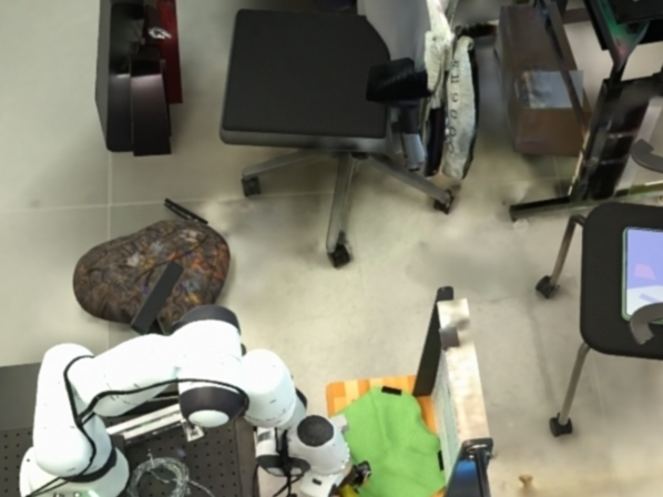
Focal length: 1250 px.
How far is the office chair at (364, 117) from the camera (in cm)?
336.6
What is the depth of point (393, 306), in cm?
371.4
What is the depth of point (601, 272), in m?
3.224
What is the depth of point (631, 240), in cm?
324.8
